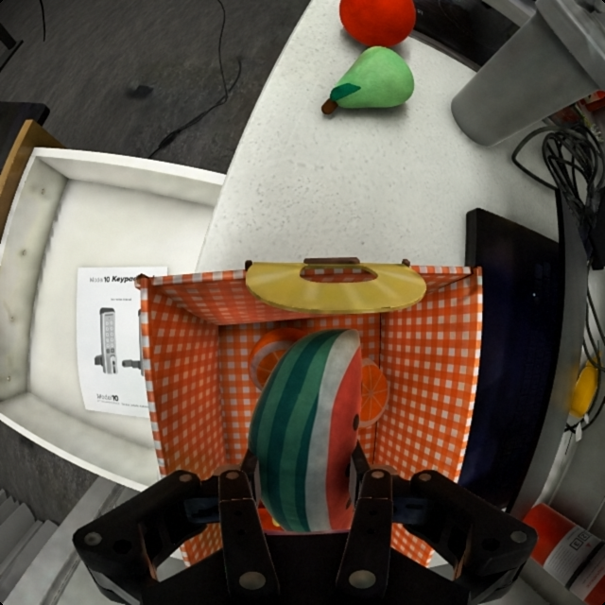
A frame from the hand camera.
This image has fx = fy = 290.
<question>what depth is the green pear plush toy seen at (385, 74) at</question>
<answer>7.6 inches.</answer>
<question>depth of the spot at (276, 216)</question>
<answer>That's 9.1 inches.</answer>
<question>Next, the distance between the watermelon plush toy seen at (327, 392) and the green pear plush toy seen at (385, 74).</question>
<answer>Best guess: 10.0 inches.</answer>
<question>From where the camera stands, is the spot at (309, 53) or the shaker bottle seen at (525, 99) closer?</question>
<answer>It's the shaker bottle seen at (525, 99).</answer>
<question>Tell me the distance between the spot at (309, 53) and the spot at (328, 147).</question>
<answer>Somewhere around 5.0 inches.</answer>
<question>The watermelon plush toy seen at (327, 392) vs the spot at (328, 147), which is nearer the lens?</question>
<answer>The closer one is the watermelon plush toy seen at (327, 392).</answer>
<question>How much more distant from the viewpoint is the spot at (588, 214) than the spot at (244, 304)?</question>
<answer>Looks like 3.5 inches.</answer>
